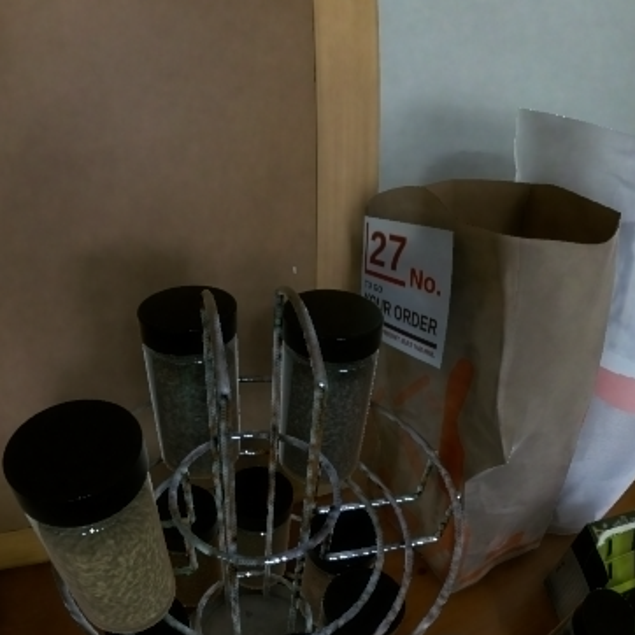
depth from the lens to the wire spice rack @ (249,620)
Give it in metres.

0.274 metres.

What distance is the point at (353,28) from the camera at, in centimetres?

It's 24.6 centimetres away.

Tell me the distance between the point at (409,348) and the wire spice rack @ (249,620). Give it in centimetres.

It comes to 21.5 centimetres.

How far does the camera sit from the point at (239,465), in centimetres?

I'd say 33.9 centimetres.

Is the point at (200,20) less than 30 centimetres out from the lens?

Yes.

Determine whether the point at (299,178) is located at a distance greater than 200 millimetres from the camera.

Yes.

